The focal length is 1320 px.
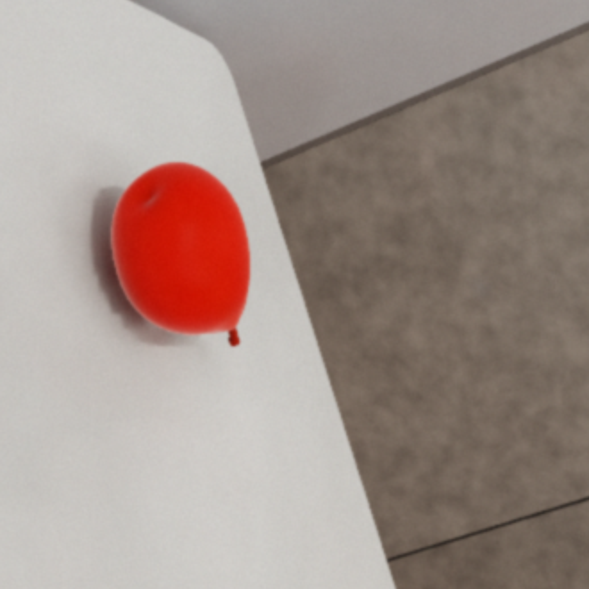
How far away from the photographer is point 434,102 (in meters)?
1.09

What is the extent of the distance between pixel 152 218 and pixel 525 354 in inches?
23.67

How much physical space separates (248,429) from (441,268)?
1.471 feet

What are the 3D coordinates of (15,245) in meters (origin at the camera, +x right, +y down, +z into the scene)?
(-0.121, -0.021, 0.585)

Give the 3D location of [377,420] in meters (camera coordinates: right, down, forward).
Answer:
(0.076, 0.116, 1.207)

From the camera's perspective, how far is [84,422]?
0.58 m

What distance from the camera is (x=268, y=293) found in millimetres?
828

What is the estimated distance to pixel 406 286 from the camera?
115.4 cm

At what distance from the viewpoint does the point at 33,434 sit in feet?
1.78

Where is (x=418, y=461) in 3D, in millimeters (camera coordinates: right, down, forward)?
(115, 155, 1213)

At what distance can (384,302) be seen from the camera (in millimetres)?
1164

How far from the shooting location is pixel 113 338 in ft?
2.07

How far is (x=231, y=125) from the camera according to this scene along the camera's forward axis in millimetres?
872

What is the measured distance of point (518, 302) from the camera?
1136mm
